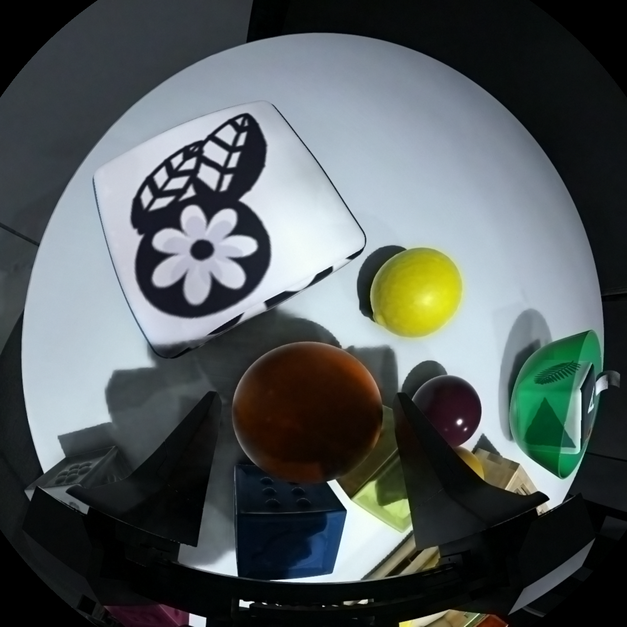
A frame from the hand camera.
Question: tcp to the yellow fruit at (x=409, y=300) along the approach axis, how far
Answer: 4.0 cm

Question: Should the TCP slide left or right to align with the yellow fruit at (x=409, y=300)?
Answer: right

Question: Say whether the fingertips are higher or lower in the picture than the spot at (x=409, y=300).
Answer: lower

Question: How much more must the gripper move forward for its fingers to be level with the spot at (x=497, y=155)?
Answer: 26.3 cm

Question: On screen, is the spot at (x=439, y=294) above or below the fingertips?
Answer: above

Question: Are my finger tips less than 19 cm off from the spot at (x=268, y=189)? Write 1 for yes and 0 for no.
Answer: 1

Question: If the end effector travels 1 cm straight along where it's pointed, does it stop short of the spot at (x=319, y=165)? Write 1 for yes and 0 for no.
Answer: 1

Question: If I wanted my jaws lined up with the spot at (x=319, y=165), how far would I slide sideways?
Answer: right by 0.5 cm

